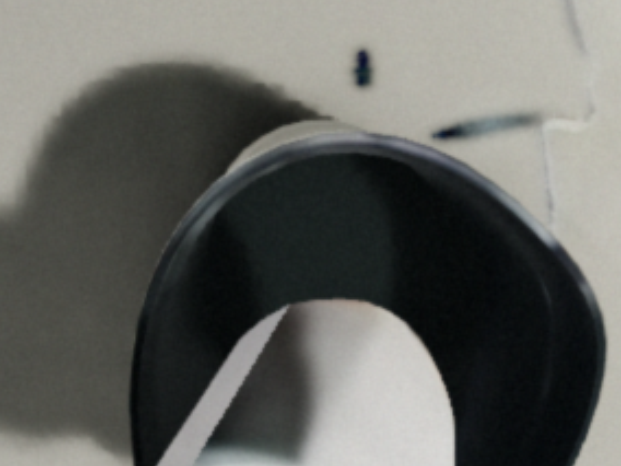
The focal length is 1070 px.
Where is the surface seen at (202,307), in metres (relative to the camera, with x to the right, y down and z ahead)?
(-0.025, 0.017, 0.245)

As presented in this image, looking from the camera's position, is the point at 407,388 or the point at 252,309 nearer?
the point at 407,388

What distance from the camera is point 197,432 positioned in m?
0.143

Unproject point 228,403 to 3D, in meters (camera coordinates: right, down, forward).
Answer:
(-0.011, 0.023, 0.146)

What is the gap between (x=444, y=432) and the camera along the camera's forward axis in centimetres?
17.3

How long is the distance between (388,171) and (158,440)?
0.275 feet

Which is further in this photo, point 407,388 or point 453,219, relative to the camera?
point 453,219

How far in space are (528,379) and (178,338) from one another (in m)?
0.071

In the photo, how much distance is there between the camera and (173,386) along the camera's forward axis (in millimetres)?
210

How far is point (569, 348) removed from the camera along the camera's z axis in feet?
0.644

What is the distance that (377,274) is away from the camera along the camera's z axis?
0.254 metres

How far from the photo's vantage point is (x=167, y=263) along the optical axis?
0.574ft

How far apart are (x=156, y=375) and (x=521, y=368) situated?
75mm

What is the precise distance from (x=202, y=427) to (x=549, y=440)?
84mm

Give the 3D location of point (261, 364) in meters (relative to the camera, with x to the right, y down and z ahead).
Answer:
(-0.007, 0.019, 0.155)

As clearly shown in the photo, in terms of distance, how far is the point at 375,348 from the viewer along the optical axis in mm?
162

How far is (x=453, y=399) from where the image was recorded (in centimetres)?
24.5

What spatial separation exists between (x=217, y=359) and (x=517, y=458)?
7.9 cm

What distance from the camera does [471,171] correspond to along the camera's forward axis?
0.566ft
